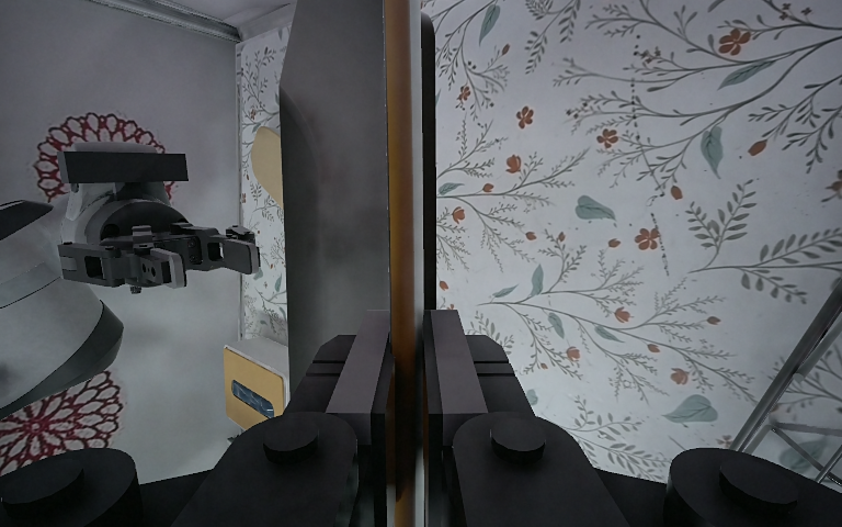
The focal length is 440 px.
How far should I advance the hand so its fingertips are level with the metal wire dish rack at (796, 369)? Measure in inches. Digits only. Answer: 3.7
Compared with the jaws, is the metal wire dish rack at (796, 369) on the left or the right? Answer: right
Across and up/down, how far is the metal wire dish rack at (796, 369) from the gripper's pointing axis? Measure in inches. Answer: right: 6.2, down: 1.9
